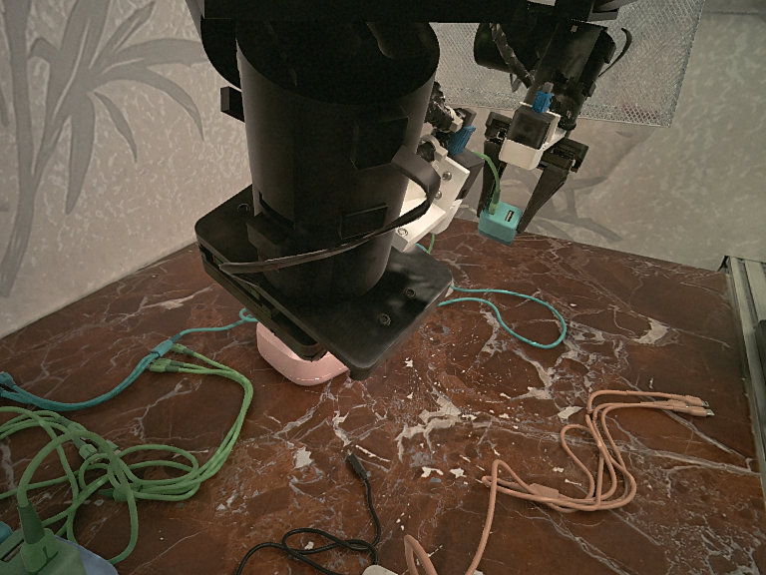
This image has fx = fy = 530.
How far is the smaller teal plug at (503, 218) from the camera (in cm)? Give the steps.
True size ~ 3.8 cm
Edges: (484, 209), (517, 224)
Size in the image = sqrt((517 - 484)**2 + (224 - 209)**2) = 36 px
Depth = focal length * true size / size in the image = 530 * 3.8 / 36 = 55.9 cm
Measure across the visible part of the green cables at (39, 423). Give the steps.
True size ~ 6.5 cm
Edges: (3, 423), (78, 423)
Size in the image = 78 - 3 = 75 px
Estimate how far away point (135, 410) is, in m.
0.47
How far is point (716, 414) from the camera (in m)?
0.49
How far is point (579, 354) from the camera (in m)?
0.56
